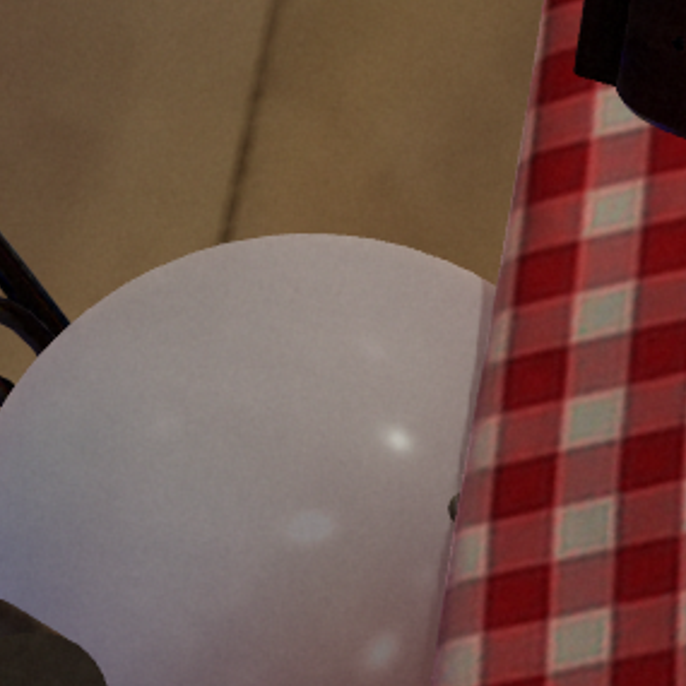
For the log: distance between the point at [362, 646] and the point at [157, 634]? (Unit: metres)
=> About 0.06 m.
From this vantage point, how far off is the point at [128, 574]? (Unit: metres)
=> About 1.49 m.
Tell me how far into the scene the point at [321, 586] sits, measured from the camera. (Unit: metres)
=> About 1.47 m.
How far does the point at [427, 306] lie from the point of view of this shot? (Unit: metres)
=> About 1.52 m.
